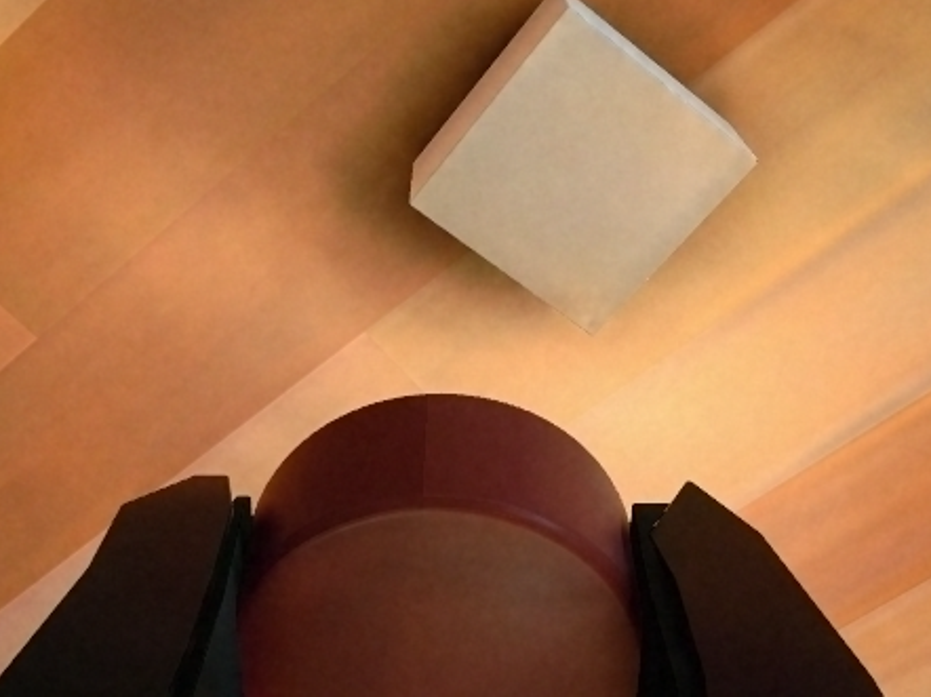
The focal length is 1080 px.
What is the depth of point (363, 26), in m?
0.135
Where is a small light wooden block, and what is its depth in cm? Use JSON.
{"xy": [569, 186], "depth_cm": 12.8}
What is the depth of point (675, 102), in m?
0.123
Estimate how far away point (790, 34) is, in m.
0.135
